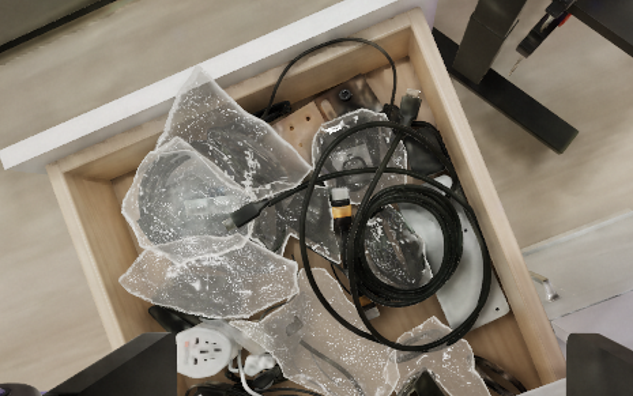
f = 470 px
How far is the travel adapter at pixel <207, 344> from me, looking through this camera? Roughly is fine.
approx. 0.5 m
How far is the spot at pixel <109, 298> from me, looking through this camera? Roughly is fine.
approx. 0.5 m
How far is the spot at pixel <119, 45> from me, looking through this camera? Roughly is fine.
approx. 1.4 m
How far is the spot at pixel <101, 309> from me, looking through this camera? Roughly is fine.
approx. 0.5 m
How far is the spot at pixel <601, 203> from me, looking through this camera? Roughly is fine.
approx. 1.2 m
